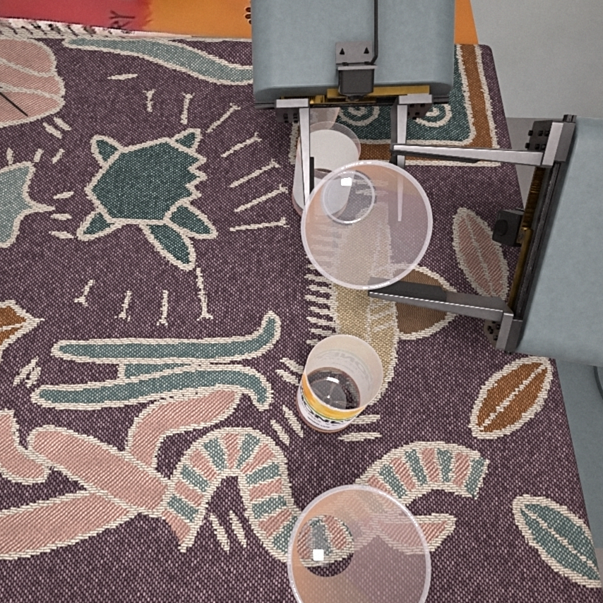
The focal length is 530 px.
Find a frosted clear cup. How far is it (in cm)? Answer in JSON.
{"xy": [355, 214], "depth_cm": 46.2}
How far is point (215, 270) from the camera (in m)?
0.549
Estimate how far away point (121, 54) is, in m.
0.646
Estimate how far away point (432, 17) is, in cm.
39.4
